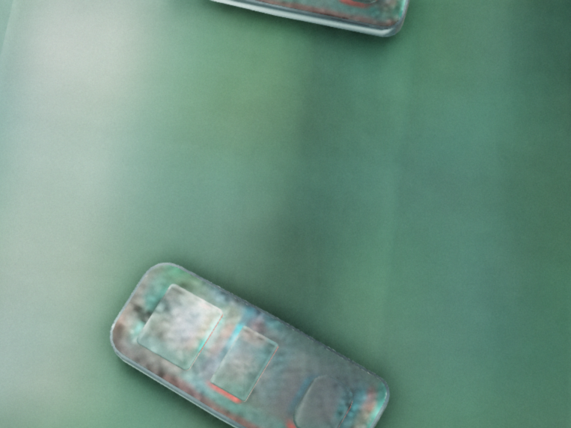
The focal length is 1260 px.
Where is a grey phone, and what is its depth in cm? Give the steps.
Location: (189, 322)
Opposite edges: (218, 418), (276, 317)
Size in the image = sqrt((276 - 218)^2 + (418 - 317)^2) = 116 px
Actual size: about 4.9 cm
Depth = focal length * actual size / size in the image = 1260 * 4.9 / 116 = 53.2 cm
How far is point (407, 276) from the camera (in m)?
0.536
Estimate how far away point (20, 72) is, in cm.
58.4
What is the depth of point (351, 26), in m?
0.566
